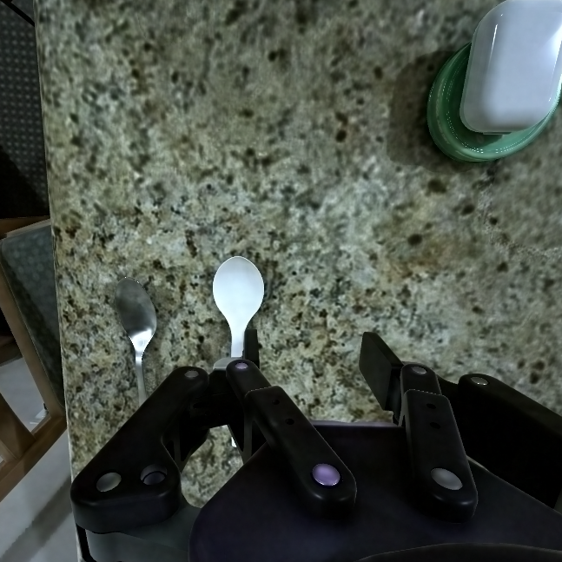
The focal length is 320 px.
To aim the TCP right at the white plastic spoon @ <232, 283>, is that up or down in the image? Up.
Relative to the gripper, is the silver spoon @ <141, 309> on the left? Write 1 for yes and 0 for no. 1
Lining up with the white rounded block @ <540, 40> — what's the left/right and up/down move for the gripper? 11.2 cm right and 14.9 cm up.
Before grasping the white plastic spoon @ <232, 283>, should you move the gripper right? Write 1 for yes and 0 for no. 0
Forward gap along the approach axis between gripper tips and the white rounded block @ <540, 40>? ~3.6 cm.
Should the end effector go left or right so it's aligned with the spot at pixel <450, 195>? Right.
fingertips to the white plastic spoon @ <232, 283>, forward component along the approach axis only? ~6.9 cm.
quick check: the spot at pixel <490, 24> left or right of the tool tip Right.
